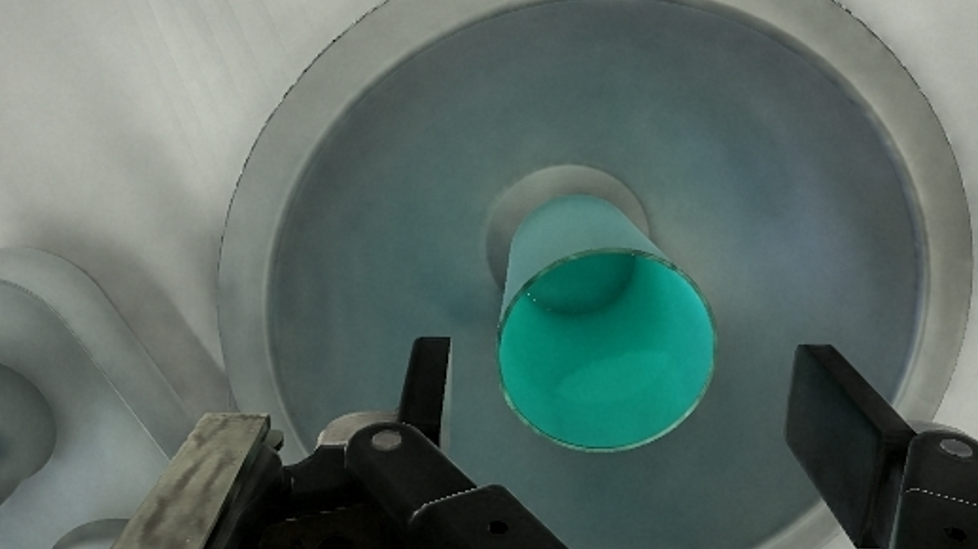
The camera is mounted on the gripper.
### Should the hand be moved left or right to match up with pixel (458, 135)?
left

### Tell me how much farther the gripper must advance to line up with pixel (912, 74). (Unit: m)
0.016 m

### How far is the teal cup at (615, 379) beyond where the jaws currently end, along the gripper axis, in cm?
3.5 cm

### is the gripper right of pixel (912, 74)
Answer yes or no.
no

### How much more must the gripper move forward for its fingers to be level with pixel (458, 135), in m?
0.063 m

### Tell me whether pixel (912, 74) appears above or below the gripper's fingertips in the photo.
above

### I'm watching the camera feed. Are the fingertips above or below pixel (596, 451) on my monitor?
above

